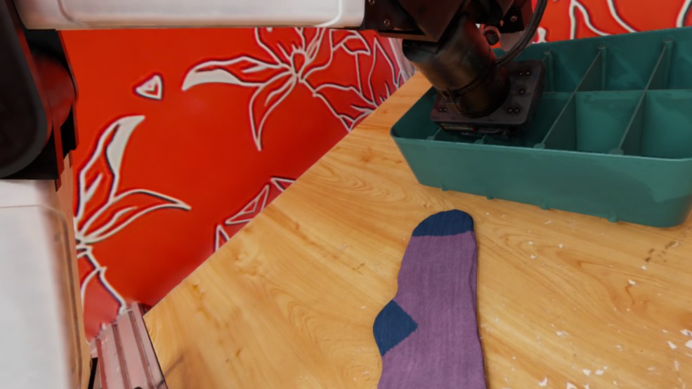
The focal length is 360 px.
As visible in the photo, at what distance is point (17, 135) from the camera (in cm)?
17.4

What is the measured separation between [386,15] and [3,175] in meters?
0.231

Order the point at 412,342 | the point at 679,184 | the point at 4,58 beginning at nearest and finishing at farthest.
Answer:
1. the point at 4,58
2. the point at 679,184
3. the point at 412,342

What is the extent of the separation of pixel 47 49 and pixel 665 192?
45.0cm

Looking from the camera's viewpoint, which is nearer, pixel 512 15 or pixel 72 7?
pixel 72 7

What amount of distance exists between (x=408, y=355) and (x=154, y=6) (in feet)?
1.072

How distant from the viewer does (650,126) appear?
0.360 metres

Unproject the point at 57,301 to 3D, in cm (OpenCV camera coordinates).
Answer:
(-18.6, 6.9, 23.6)

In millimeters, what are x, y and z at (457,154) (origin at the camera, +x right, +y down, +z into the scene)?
(122, -44, 394)

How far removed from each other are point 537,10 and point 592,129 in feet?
0.597

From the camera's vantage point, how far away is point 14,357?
23.7 cm

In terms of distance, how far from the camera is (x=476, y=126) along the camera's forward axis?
0.373 metres

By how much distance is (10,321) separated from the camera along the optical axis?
227mm

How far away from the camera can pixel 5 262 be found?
0.698 feet

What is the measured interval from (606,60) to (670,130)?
13.0 centimetres

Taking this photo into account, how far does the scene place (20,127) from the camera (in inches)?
6.83

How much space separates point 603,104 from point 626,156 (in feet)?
0.407

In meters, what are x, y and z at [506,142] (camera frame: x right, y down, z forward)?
(0.190, -0.061, 0.427)

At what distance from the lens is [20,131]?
174 mm

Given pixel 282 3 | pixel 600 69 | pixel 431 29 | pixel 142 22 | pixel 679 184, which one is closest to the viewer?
pixel 142 22

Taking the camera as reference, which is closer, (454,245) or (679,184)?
(679,184)

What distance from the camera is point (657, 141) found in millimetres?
365

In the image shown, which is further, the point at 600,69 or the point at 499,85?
the point at 600,69
